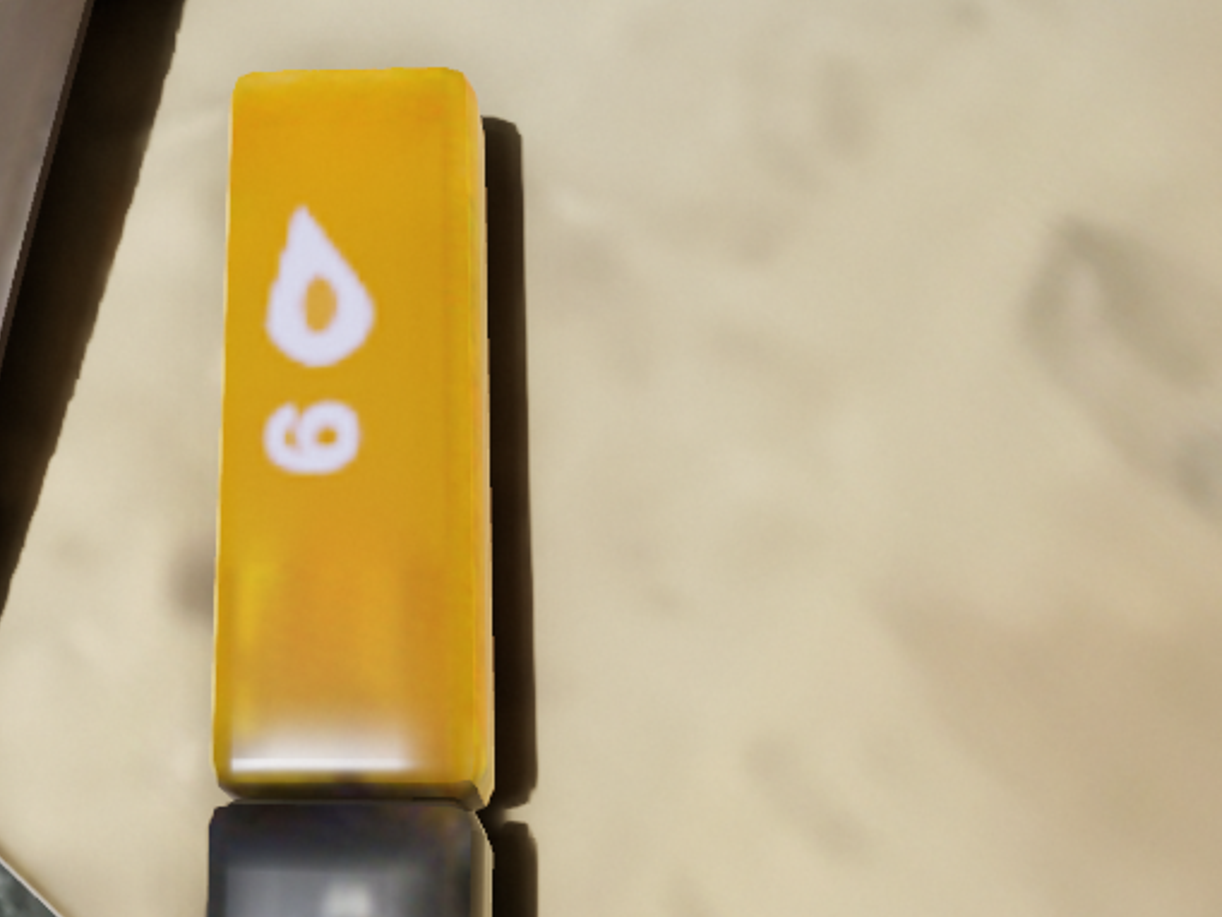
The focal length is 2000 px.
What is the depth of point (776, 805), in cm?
14.4
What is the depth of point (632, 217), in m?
0.162
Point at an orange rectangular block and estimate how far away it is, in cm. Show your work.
Pixel: (390, 694)
Opposite edges: (216, 570), (492, 574)
Size in pixels = √((492 − 216)² + (574 − 570)²) = 276 px
Real size ≈ 2.0 cm
Distance from the camera = focal length × real size ÷ size in pixels = 2000 × 2.0 ÷ 276 = 14.5 cm
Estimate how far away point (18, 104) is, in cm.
15.9
